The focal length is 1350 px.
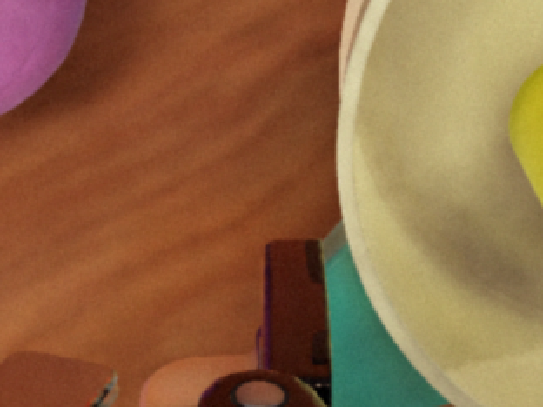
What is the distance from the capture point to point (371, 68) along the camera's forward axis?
26.7 centimetres

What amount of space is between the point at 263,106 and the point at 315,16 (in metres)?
0.022

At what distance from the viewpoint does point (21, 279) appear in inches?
11.39

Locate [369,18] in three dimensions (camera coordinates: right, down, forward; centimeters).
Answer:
(1.5, -2.9, 20.6)

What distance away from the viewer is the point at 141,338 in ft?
0.965

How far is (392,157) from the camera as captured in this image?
274 mm

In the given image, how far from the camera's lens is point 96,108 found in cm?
27.5

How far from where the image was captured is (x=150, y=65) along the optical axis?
0.272m

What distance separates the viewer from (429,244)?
0.912ft

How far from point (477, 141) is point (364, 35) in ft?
0.242

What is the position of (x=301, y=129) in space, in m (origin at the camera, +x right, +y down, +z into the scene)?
(0.006, -0.015, 0.277)

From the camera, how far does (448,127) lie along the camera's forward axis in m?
0.273

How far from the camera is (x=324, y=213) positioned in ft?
0.929

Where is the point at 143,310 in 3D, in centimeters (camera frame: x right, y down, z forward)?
(-2.8, 2.3, 29.2)
